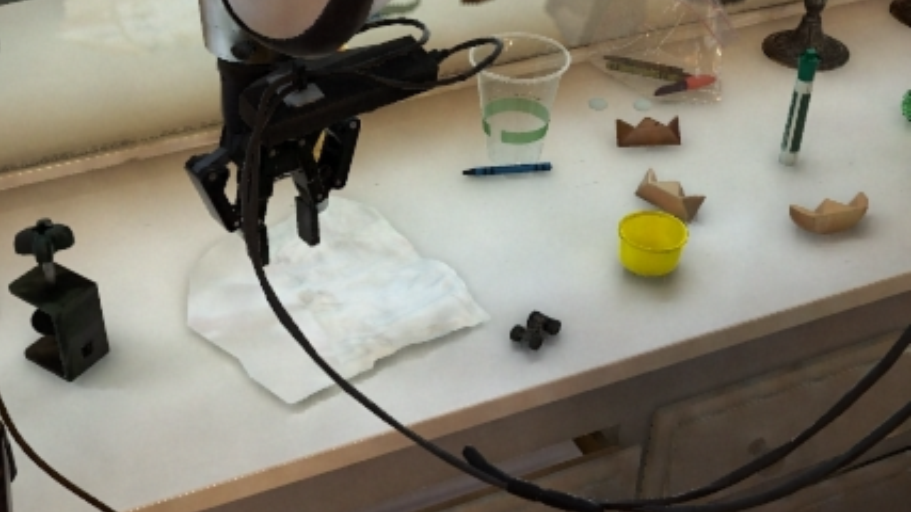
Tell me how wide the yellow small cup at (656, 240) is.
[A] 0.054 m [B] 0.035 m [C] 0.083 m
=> [A] 0.054 m
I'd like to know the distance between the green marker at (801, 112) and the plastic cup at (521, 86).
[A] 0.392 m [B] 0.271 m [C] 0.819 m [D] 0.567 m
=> [B] 0.271 m
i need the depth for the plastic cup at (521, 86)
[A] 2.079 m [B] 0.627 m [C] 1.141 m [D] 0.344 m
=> [C] 1.141 m
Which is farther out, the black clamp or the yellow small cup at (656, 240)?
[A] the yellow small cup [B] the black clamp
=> [A] the yellow small cup
